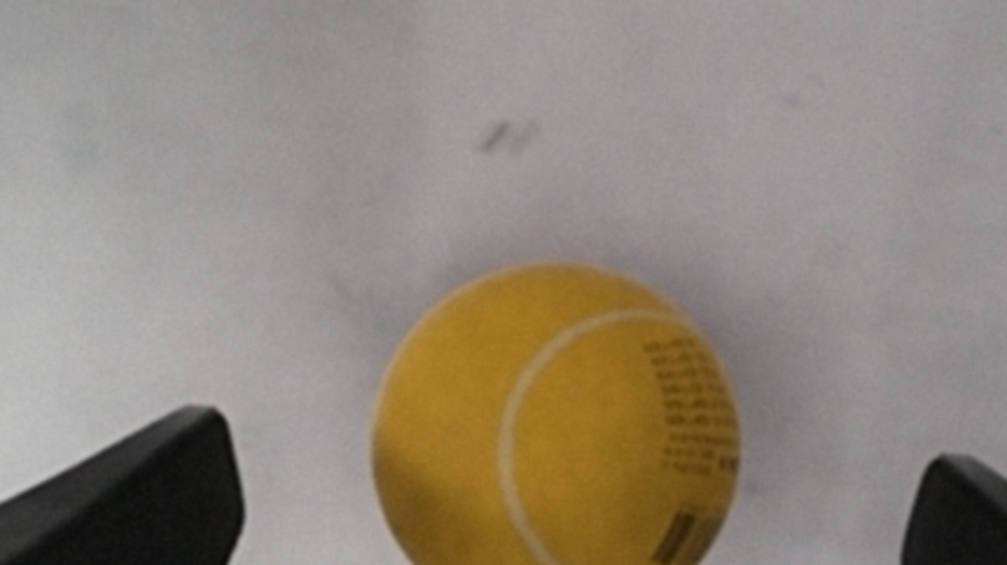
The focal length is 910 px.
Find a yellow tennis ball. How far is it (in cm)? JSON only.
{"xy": [606, 458], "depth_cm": 11.7}
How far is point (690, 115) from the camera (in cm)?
16.6
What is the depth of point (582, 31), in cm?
16.4
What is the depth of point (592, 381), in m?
0.118
